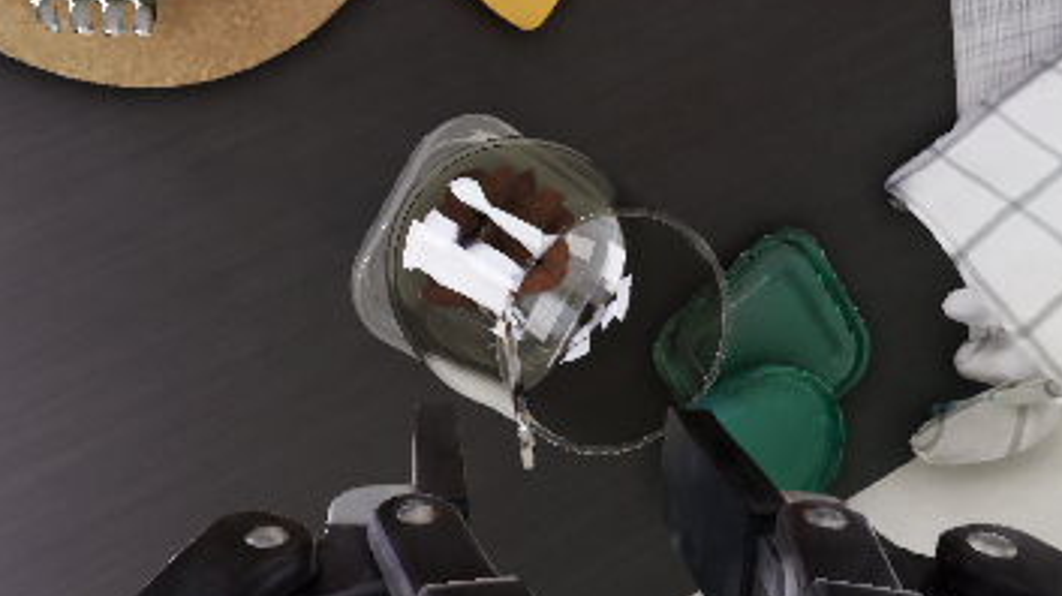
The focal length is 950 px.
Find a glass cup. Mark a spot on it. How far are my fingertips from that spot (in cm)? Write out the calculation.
Where the fingertips would meet: pixel (557, 454), depth ≈ 17.0 cm
Glass cup: pixel (651, 332), depth ≈ 31.4 cm
Forward = object depth - fingertip depth = 31.4 - 17.0 = 14.4 cm
Right of the fingertips ≈ 5.1 cm
Down from the fingertips ≈ -0.5 cm
Straight-line distance = sqrt(forward^2 + right^2 + down^2) = sqrt(14.4^2 + 5.1^2 + (-0.5)^2) = 15.3 cm
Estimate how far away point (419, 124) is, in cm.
36.0
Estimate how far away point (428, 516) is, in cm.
12.0
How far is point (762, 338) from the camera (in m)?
0.42
